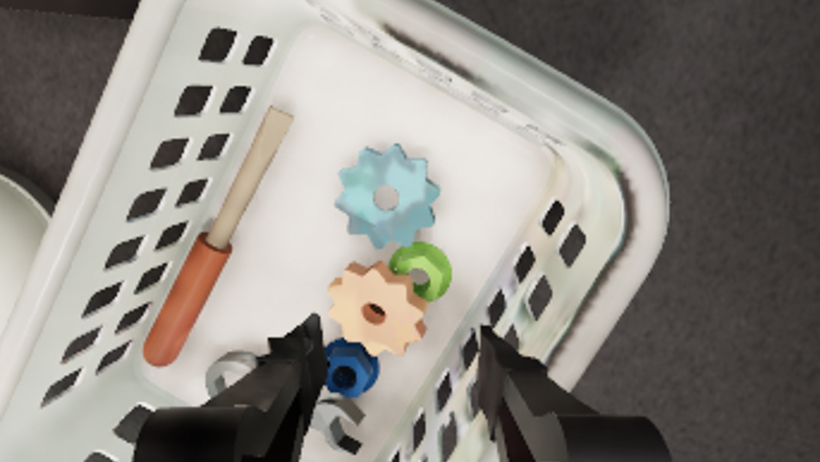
**Question:** What is the full left/right, up/down, forward/back move of the jaws toward the toy screwdriver near [158, 353]? Measure in centimeters. Roughly is fine. Reply in plain English.
**Answer:** 13 centimeters to the left, 9 centimeters down and 14 centimeters forward in the gripper frame.

**Question:** Estimate the distance from the fingertips to the green toy nut near [402, 262]. Measure in centimeters. Roughly is fine. Tell me briefly.
**Answer:** Something like 14 centimeters.

**Question:** I need to center on the spot at [713, 324]. Shift left or right? Tell me briefly.
**Answer:** For the spot at [713, 324], it's right.

**Question:** Along the tool's pointing axis, how far past the tip is the spot at [713, 324]? Measure in centimeters. Roughly is fine. Tell me briefly.
**Answer:** About 12 centimeters, forward only.

